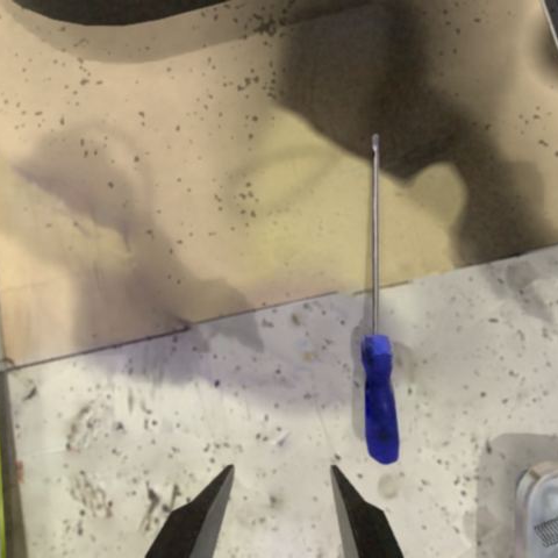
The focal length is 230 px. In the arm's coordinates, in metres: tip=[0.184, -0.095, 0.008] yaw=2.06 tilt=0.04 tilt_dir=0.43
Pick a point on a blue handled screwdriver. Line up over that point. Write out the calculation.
Blue handled screwdriver: pixel (384, 396)
Spot straight below the gripper: (287, 386)
Error right in the picture ≈ 0.079 m
Error up in the picture ≈ 0.002 m
Picture right, in the arm's axes = (cos(yaw), sin(yaw)) = (cos(2.06), sin(2.06)) = (-0.470, 0.883)
Picture up, in the arm's axes = (-sin(yaw), cos(yaw)) = (-0.883, -0.470)
Move = error right * picture right + error up * picture up = 0.079 * (-0.470, 0.883) + 0.002 * (-0.883, -0.470) = (-0.039, 0.069) m
Goal = tip + move = (0.184, -0.095) + (-0.039, 0.069) = (0.145, -0.026) m
Length of the move = sqrt((-0.039)^2 + 0.069^2) = 0.079 m
Lined up before the move (within 0.02 m)? 0.079 >= 0.02, so no
